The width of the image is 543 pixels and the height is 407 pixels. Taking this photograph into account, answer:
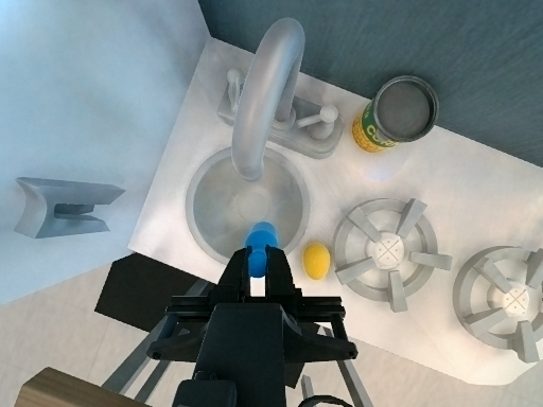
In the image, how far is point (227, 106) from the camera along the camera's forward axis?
235 mm

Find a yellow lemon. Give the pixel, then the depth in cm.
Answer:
(314, 257), 22.0 cm

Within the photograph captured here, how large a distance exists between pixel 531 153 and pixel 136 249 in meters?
0.503

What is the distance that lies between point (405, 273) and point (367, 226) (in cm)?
9.1

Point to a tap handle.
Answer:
(327, 118)

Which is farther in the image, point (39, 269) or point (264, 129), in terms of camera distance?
point (39, 269)

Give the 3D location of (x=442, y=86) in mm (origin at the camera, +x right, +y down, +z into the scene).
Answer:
(170, -116, 194)

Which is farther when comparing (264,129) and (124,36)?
(124,36)

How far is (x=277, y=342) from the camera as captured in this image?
64mm

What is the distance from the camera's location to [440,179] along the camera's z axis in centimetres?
25.1

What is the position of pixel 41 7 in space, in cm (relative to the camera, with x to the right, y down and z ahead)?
(-12.1, -10.3, 10.3)

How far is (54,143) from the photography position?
0.433ft

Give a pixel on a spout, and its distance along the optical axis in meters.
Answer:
[279,87], 0.091 meters

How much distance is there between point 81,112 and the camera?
0.460ft

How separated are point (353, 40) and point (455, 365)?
0.406 meters

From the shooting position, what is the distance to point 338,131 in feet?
0.772

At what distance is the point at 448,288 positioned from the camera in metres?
0.253

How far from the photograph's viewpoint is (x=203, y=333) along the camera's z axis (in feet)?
0.275

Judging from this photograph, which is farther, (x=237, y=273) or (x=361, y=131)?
(x=361, y=131)

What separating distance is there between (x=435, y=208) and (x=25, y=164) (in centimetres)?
38.8
